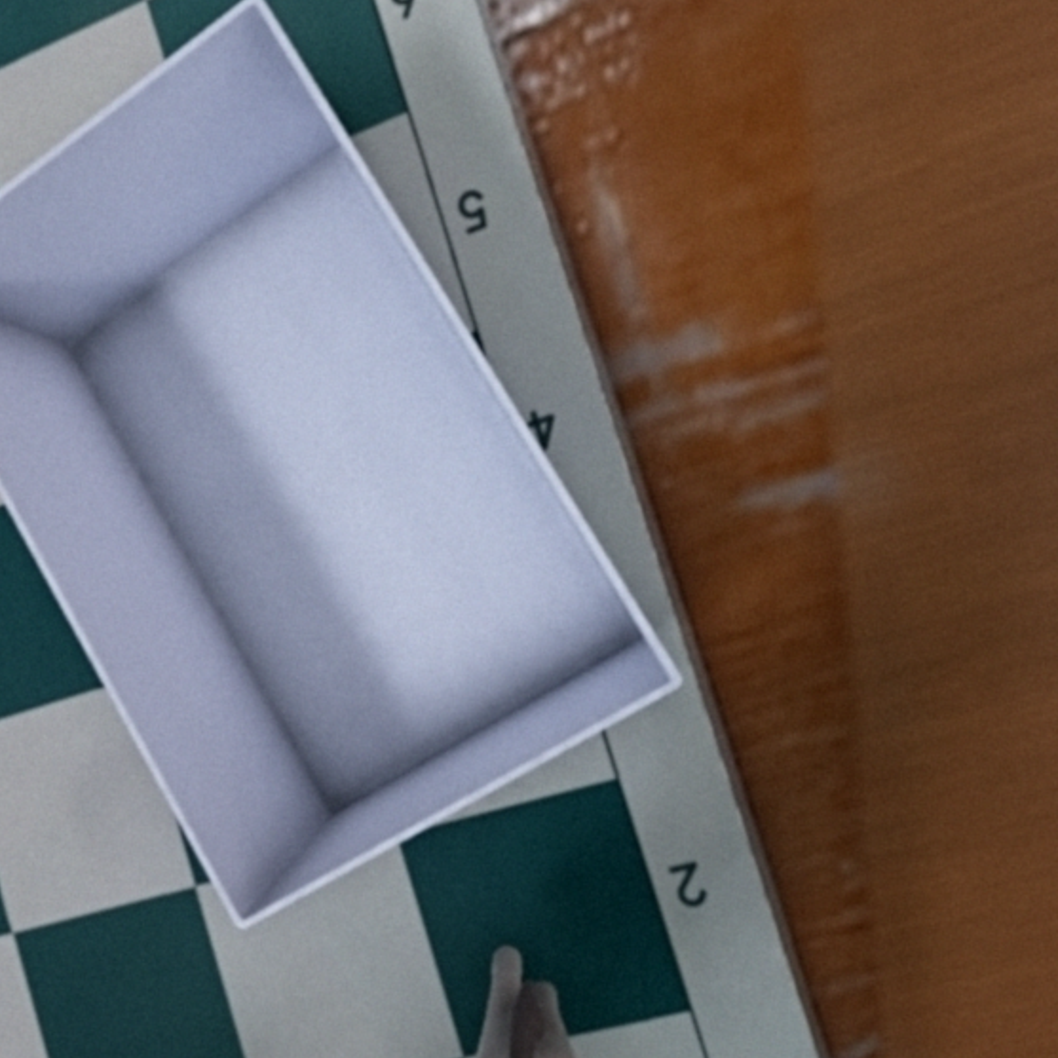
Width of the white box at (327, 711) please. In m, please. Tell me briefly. To fit around the white box at (327, 711), the fingers should spread 0.106 m.
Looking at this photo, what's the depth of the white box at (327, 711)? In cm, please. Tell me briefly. The distance from the camera to the white box at (327, 711) is 17.1 cm.
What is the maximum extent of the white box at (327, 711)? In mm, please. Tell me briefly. Along its longest axis, the white box at (327, 711) measures 151 mm.
